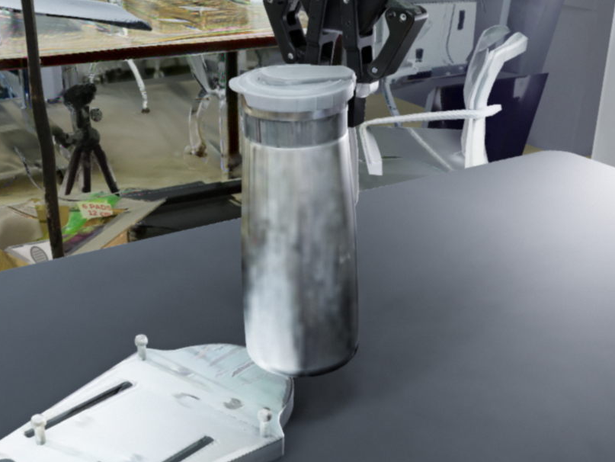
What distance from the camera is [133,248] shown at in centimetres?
100.3

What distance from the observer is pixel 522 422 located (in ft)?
2.256

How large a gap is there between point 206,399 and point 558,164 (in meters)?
0.873

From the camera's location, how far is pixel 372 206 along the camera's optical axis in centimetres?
114.7

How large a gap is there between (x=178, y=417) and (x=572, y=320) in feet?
1.451

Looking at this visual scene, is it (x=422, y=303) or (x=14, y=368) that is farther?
(x=422, y=303)

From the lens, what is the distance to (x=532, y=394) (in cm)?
72.6

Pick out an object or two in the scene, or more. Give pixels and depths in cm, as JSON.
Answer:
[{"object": "round lid", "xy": [334, 80], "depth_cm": 56.5}, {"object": "silver container", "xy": [282, 152], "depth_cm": 55.8}]

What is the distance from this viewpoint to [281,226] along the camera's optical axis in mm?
580

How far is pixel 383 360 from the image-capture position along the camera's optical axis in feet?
2.546

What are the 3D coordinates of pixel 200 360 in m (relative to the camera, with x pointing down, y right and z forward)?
(0.120, -0.099, 0.737)

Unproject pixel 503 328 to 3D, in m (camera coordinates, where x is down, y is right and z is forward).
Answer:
(0.104, 0.208, 0.833)

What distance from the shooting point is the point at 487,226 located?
108.3 centimetres

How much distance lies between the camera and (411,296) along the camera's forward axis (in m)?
0.895

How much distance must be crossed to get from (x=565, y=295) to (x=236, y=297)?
37.8 cm

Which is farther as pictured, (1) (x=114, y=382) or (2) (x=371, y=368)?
(2) (x=371, y=368)

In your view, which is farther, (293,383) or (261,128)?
(293,383)

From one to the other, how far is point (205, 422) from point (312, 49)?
0.315 metres
